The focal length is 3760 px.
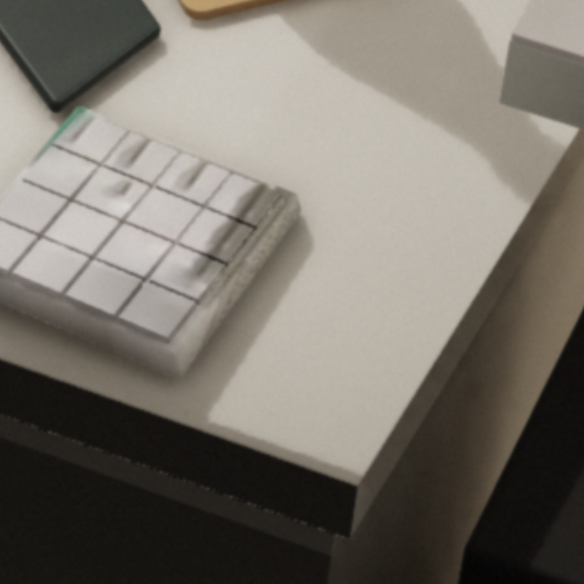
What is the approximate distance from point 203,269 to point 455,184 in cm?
12.6

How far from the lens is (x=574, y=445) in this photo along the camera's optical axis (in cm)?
144.2

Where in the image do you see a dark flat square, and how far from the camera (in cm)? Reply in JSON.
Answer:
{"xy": [57, 25], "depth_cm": 149.3}

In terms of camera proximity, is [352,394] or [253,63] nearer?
[352,394]

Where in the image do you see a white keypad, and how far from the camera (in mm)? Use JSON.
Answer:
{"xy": [110, 228], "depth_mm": 1396}

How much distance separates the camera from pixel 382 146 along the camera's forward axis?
4.826 ft

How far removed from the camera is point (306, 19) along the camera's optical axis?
1.521m

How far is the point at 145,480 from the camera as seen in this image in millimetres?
1385

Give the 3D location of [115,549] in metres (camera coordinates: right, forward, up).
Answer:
(-0.067, 1.419, -0.097)

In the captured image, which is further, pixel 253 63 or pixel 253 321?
pixel 253 63

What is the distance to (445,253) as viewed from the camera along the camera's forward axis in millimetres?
1432

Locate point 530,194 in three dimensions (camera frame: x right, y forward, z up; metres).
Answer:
(0.092, 1.459, 0.038)

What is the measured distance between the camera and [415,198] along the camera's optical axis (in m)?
1.452

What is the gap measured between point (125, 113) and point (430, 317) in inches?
6.13

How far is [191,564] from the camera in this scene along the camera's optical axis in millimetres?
1407

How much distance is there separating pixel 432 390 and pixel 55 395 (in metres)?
0.142

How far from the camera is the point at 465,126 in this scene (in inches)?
58.41

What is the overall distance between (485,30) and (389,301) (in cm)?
16.5
